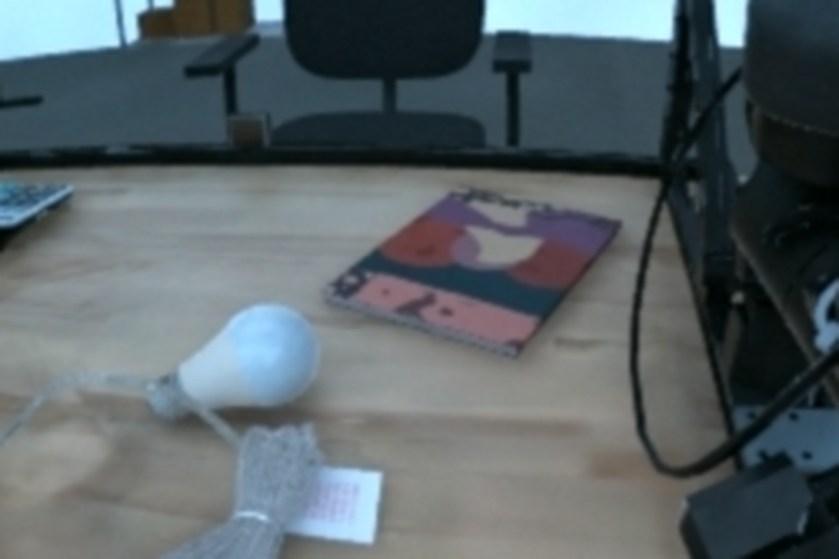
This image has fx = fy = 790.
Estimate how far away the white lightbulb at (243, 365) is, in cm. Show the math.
True span ≈ 5.1 cm
Edge pixels: (219, 336), (275, 405)
Span in pixels = √((275 − 219)² + (405 − 336)²) = 89 px
Distance = focal length × true span / span in pixels = 790 × 5.1 / 89 = 45.3 cm
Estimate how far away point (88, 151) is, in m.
0.77
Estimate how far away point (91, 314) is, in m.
0.54
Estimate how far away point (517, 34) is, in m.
1.52
